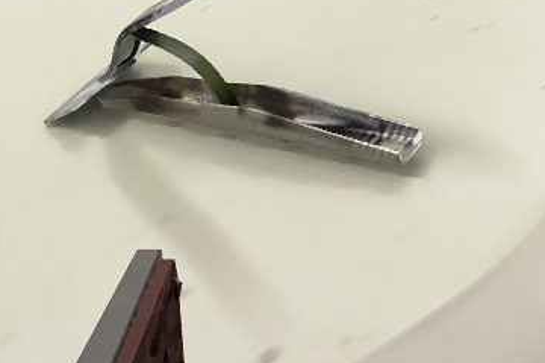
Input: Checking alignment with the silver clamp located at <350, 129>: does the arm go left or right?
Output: Left.
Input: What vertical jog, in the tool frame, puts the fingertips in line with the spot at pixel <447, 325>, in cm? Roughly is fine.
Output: The gripper should go 11 centimetres down.
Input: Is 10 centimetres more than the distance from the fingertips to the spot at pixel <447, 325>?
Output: no
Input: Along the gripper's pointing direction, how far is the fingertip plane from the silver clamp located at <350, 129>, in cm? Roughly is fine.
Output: Roughly 26 centimetres ahead of the tips.
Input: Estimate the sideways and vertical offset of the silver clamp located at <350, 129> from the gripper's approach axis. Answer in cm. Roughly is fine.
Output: Go 4 centimetres left and 10 centimetres down.
